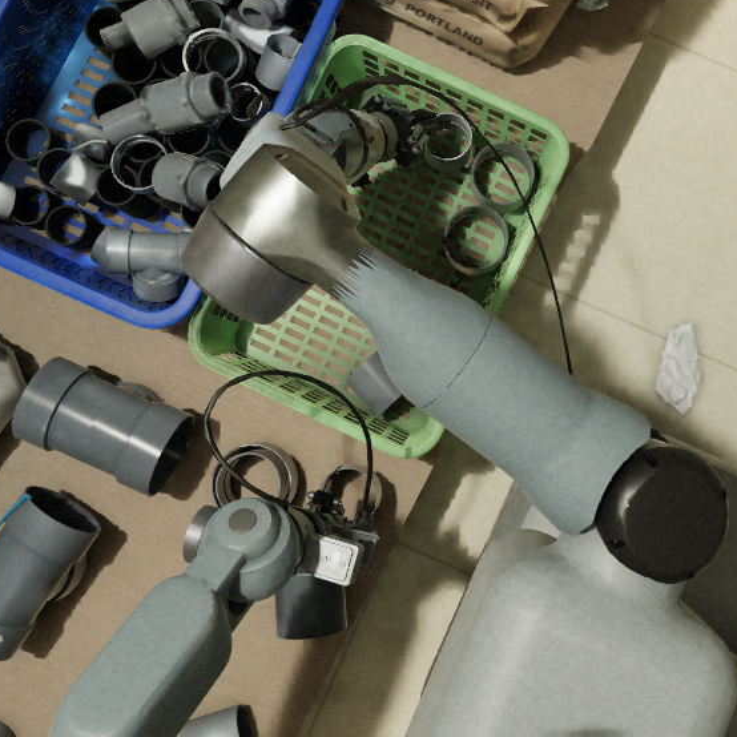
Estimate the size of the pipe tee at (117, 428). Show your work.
Actual size: about 21.2 cm
Edge pixels: (25, 387), (181, 457)
Size in the image = sqrt((181 - 25)^2 + (457 - 387)^2) = 171 px
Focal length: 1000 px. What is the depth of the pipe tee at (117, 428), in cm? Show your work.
Depth = focal length * actual size / size in the image = 1000 * 21.2 / 171 = 124.0 cm
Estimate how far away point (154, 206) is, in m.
1.346
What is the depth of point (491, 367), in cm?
70.7
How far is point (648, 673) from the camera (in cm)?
69.4
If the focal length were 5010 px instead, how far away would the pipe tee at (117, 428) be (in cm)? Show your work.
Depth = focal length * actual size / size in the image = 5010 * 21.2 / 171 = 621.1 cm
